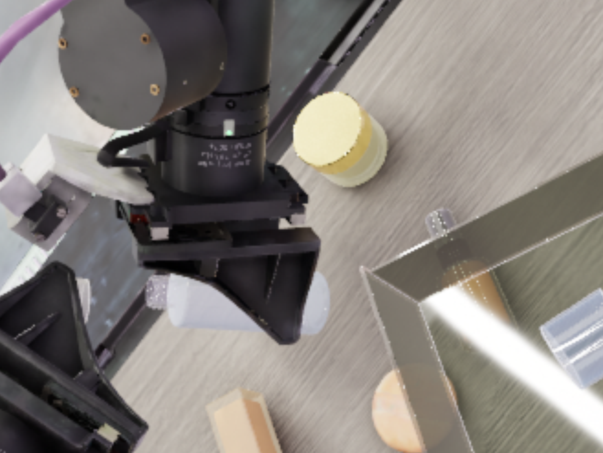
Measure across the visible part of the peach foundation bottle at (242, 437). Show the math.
Physical size ~ 4.0 cm
Opposite edges: (218, 446), (272, 428)
Apparent size = sqrt((272 - 218)**2 + (446 - 428)**2) = 57 px
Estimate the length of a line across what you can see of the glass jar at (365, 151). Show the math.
Physical size ~ 5.0 cm
Opposite edges: (338, 184), (384, 130)
Apparent size = sqrt((384 - 338)**2 + (184 - 130)**2) = 71 px
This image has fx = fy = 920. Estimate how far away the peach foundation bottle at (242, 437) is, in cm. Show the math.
Depth = focal length * physical size / apparent size = 920 * 4.0 / 57 = 64.6 cm
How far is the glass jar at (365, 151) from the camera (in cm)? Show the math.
Depth = focal length * physical size / apparent size = 920 * 5.0 / 71 = 64.8 cm
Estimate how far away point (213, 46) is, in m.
0.42
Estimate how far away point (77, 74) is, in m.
0.41
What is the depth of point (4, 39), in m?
0.37
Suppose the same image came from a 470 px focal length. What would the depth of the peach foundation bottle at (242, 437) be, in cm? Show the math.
Depth = focal length * physical size / apparent size = 470 * 4.0 / 57 = 33.0 cm
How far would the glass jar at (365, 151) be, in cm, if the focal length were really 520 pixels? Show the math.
Depth = focal length * physical size / apparent size = 520 * 5.0 / 71 = 36.6 cm
